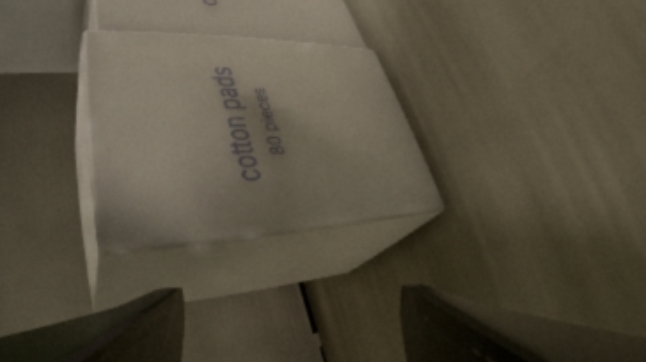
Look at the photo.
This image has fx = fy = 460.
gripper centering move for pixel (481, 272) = Right 8 centimetres; up 0 centimetres.
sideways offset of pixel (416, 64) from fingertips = Right 6 centimetres.
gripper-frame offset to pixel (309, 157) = Right 1 centimetre; up 5 centimetres; forward 6 centimetres.
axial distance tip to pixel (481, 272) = 7 centimetres.
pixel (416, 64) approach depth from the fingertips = 9 centimetres.
